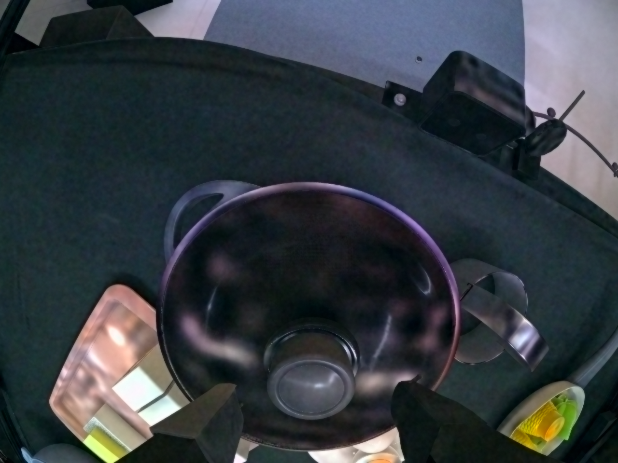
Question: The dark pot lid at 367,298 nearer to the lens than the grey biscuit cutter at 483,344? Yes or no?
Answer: Yes.

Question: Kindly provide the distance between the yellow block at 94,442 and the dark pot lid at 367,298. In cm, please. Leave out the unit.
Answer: 25.0

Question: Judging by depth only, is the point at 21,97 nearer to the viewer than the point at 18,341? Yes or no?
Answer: Yes.

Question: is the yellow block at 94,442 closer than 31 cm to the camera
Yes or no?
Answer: Yes.

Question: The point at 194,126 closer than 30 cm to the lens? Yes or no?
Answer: Yes.

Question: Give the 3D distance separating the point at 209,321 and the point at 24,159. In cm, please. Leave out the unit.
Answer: 22.9

